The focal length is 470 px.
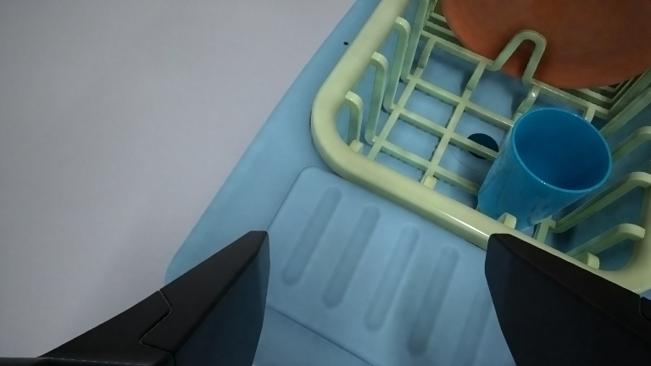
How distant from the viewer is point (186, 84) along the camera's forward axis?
316 millimetres

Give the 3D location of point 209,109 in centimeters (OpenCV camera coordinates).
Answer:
(-7.5, -4.8, 30.8)

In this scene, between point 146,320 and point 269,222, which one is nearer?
point 146,320

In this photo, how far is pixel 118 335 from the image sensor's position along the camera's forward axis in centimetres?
6.1

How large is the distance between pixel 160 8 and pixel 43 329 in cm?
23.0

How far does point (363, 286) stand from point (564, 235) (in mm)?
135

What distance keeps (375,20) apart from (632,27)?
0.110 metres

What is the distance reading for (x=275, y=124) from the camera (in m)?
0.187

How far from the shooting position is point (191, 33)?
0.337 metres

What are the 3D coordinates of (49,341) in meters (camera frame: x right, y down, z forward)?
(-0.137, 0.079, 0.235)

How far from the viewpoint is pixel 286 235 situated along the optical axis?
0.162 metres

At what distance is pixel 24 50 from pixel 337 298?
293mm

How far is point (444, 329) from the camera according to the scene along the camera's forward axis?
0.152 metres

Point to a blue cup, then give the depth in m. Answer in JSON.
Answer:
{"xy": [546, 161], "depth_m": 0.224}

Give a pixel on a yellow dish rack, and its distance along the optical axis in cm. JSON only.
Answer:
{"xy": [345, 162], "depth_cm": 17.1}

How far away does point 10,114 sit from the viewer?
0.295 meters

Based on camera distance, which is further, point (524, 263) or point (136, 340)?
point (524, 263)

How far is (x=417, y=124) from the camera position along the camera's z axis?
10.26 inches

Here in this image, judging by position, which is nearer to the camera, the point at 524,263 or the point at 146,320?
the point at 146,320
